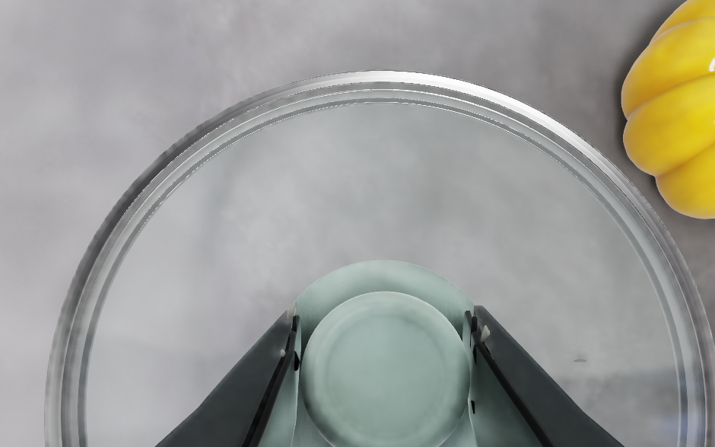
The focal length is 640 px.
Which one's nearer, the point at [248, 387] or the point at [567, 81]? the point at [248, 387]
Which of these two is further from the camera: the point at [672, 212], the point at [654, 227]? the point at [672, 212]
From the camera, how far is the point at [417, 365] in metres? 0.109 m
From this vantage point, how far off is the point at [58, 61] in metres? 0.250 m
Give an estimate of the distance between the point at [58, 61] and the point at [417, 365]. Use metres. 0.208 m
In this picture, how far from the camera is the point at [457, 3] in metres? 0.254 m
